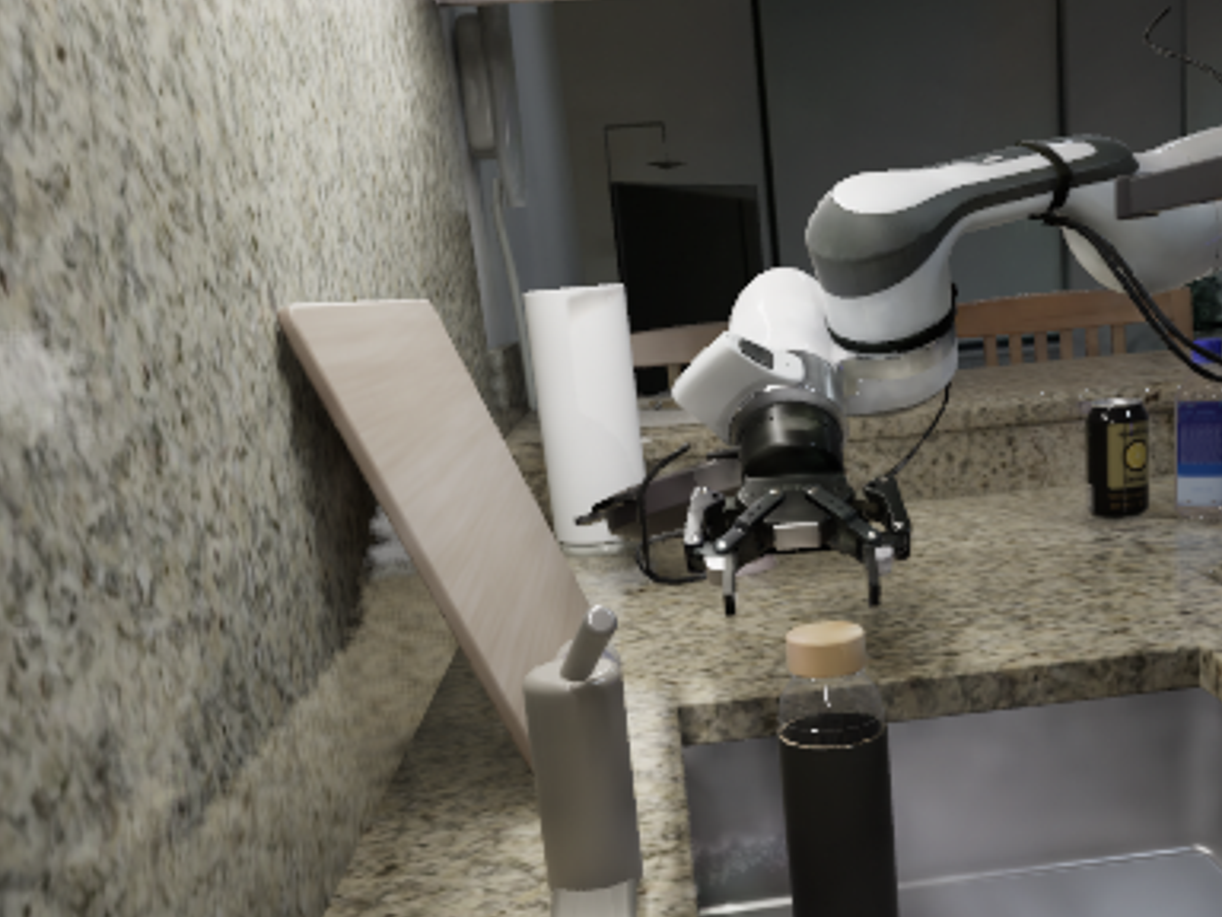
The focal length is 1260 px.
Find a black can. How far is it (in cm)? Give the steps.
Position in the image: (1105, 428)
Opposite edges: (1116, 398), (1116, 522)
Size in pixels = 522 - 398 = 124 px
Real size ~ 12.9 cm
Distance from the camera = focal length * real size / size in pixels = 1260 * 12.9 / 124 = 131.1 cm
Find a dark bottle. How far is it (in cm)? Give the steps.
Position in the image: (848, 877)
Opposite edges: (786, 829), (893, 819)
Size in pixels = sqrt((893 - 786)**2 + (829 - 819)**2) = 107 px
Real size ~ 7.0 cm
Distance from the camera = focal length * real size / size in pixels = 1260 * 7.0 / 107 = 82.4 cm
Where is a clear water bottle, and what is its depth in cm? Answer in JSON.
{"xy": [1210, 498], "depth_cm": 130.9}
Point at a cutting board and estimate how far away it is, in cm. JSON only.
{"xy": [494, 619], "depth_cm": 75.4}
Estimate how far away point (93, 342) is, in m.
0.42
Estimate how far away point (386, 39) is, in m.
1.04
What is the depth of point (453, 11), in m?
1.69
